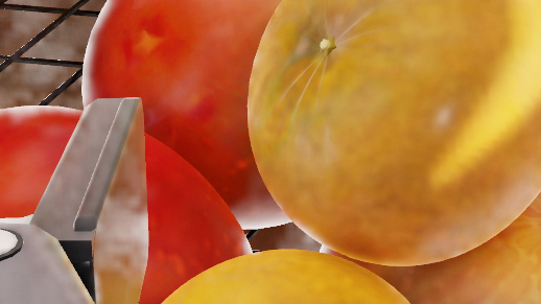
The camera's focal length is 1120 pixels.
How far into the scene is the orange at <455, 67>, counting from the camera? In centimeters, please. 15.0 cm
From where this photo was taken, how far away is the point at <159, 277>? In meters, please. 0.178 m
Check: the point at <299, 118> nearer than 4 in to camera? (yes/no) No
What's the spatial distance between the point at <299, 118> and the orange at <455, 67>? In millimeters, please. 25 mm
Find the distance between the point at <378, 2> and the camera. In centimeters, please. 15.8 cm
